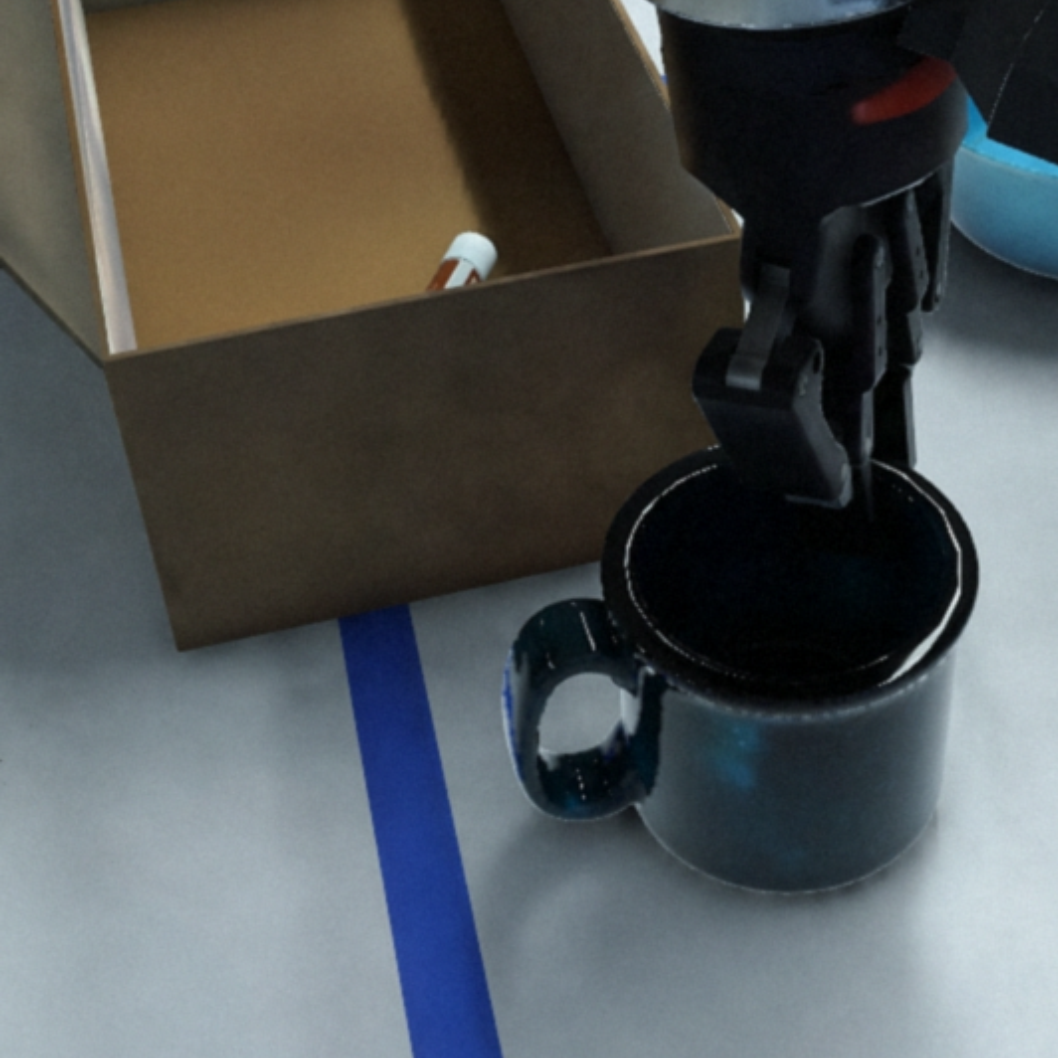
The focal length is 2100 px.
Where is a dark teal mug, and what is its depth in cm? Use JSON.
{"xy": [724, 732], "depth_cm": 55.9}
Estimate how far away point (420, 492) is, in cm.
66.7
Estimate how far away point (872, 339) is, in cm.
54.6
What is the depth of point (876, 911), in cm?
60.2
